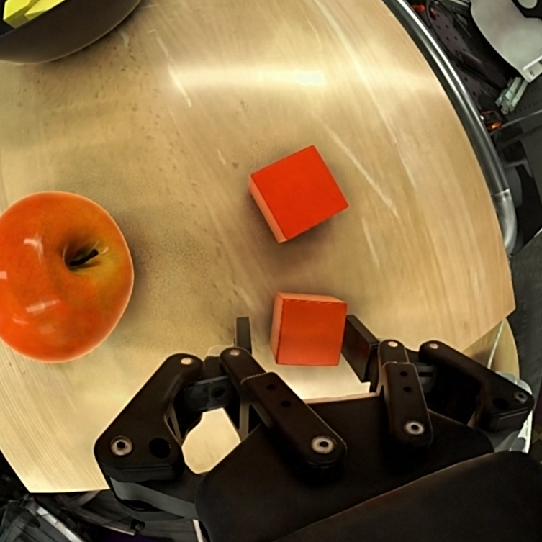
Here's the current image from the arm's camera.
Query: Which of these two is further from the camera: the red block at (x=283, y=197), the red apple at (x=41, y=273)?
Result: The red block.
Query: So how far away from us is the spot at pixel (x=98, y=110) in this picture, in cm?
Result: 14.7 centimetres.
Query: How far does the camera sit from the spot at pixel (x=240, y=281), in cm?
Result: 16.4 centimetres.
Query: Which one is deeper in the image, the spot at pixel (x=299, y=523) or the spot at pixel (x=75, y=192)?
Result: The spot at pixel (x=75, y=192).
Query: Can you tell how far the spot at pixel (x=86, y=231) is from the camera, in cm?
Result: 10.3 centimetres.
